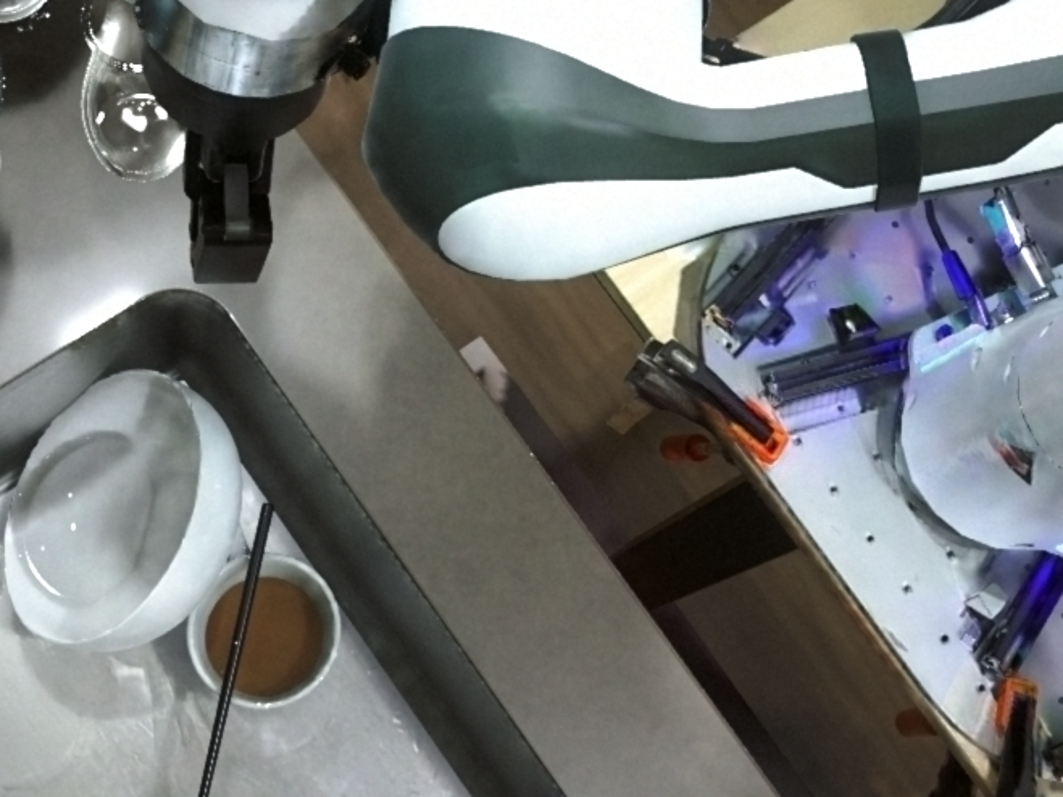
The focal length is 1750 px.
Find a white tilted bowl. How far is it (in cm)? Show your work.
Location: (136, 547)
Edges: (71, 648), (178, 381)
Size in pixels = sqrt((178 - 71)^2 + (648 - 381)^2) = 288 px
Actual size ≈ 16.5 cm
Depth = focal length * actual size / size in pixels = 1750 * 16.5 / 288 = 100.3 cm
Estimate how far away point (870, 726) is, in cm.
188.5
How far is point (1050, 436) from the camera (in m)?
1.012
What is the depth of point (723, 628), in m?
1.888
